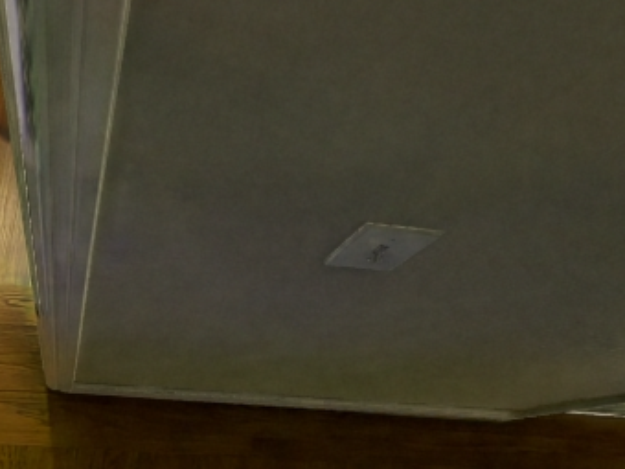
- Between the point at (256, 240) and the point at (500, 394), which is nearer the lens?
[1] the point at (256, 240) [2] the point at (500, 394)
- [1]
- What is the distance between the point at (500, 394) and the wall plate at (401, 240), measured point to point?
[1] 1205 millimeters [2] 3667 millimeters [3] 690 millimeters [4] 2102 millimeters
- [1]
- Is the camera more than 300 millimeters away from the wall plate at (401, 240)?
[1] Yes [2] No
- [1]
